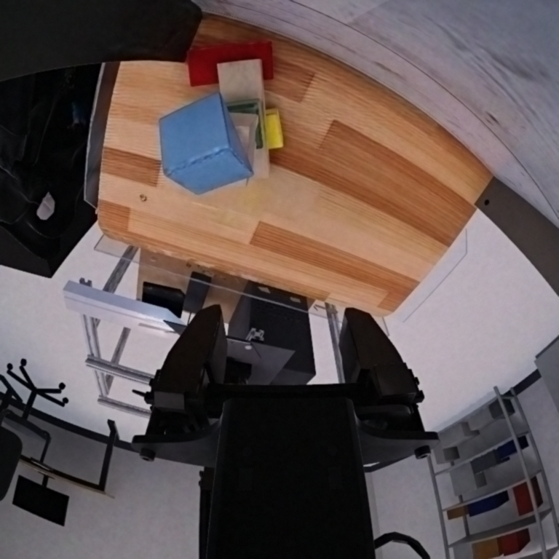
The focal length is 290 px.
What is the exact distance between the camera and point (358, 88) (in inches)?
7.68

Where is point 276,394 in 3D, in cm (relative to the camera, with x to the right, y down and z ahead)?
(-0.1, 4.0, 9.4)

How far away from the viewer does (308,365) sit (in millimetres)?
617

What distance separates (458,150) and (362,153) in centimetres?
10.4

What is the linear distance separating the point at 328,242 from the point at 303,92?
6.10 inches

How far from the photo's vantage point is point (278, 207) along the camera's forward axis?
0.887 feet

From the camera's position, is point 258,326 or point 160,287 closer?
point 160,287

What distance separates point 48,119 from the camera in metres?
0.240

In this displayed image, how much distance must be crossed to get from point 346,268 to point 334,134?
0.502 ft

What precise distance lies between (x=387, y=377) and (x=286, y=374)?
1.773ft

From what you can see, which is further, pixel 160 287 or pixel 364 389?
pixel 160 287

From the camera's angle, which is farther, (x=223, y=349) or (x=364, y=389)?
(x=223, y=349)

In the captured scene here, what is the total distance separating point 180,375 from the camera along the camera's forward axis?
0.289ft

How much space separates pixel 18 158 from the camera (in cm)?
21.1

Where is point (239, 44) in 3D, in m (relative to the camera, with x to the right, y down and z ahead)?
(-0.027, -0.161, 0.149)

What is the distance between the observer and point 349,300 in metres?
0.357

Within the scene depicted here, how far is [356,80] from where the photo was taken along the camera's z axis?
0.191 m
